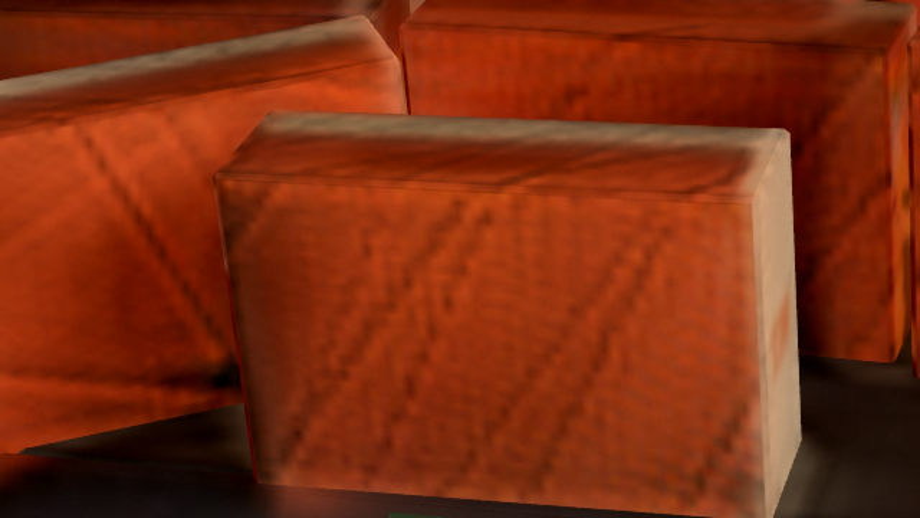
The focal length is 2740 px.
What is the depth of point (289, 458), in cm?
58.5
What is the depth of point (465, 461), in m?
0.572
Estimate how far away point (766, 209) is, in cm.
53.6
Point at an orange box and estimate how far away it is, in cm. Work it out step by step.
Location: (513, 295)
Edges: (230, 303), (797, 325)
Apparent span = √((797 − 230)² + (325 − 303)²) = 567 px
Real span ≈ 11.7 cm
Depth = focal length × real span / apparent span = 2740 × 11.7 / 567 = 56.5 cm
